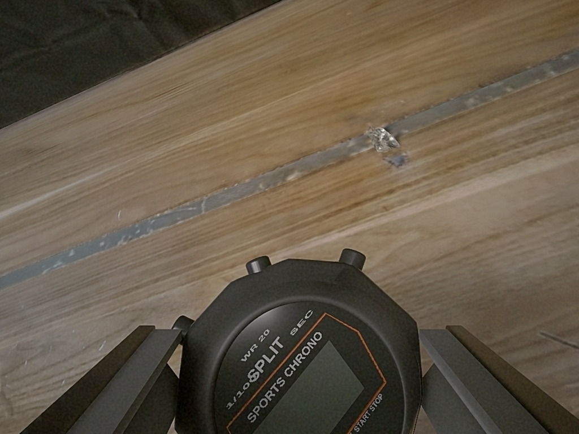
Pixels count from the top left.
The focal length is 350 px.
The actual distance between the spot at pixel [167, 352] and the spot at pixel [84, 280] is close to 315 mm.
Between the spot at pixel [351, 24] and the spot at pixel [350, 294], the object deeper in the scene is the spot at pixel [351, 24].
The z-distance from the camera to the spot at pixel [114, 125] is 442 mm.
The depth of the spot at pixel [84, 280] is 344 mm.
Relative to the camera, the spot at pixel [167, 352] sits at a depth of 82 mm.
The spot at pixel [336, 16] is at a depth of 406 mm.
The picture puts the spot at pixel [475, 231] at a depth of 253 mm.
